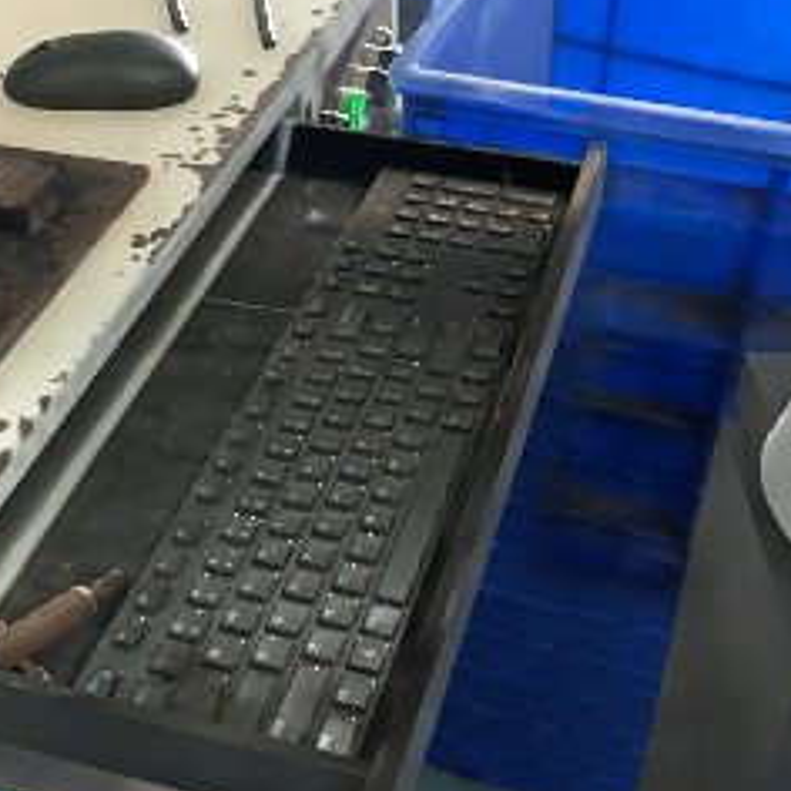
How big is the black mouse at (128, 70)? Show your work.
Physical size ≈ 11.8 cm
Opposite edges: (7, 70), (201, 70)
Size in the image = 201 - 7 = 194 px
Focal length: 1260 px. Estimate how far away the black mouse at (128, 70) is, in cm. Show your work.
Depth = focal length · physical size / size in the image = 1260 · 11.8 / 194 = 76.6 cm
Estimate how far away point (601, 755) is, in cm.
126.5
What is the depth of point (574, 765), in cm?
129.1
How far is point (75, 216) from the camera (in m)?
0.674
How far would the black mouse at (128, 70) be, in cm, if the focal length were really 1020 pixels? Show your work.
Depth = focal length · physical size / size in the image = 1020 · 11.8 / 194 = 62.0 cm
